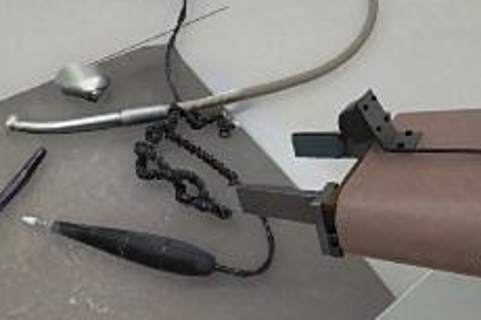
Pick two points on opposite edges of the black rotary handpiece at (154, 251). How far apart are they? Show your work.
Actual span ≈ 18.4 cm
Endpoints: (23, 218), (225, 269)
Span in pixels = √((225 − 23)² + (269 − 218)²) = 208 px
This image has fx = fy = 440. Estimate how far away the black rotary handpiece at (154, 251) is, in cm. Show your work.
Depth = focal length × actual span / span in pixels = 440 × 18.4 / 208 = 38.9 cm
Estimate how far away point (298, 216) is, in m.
0.29
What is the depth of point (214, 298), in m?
0.37
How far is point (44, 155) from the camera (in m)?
0.43
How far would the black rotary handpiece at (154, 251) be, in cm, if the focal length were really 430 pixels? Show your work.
Depth = focal length × actual span / span in pixels = 430 × 18.4 / 208 = 38.0 cm
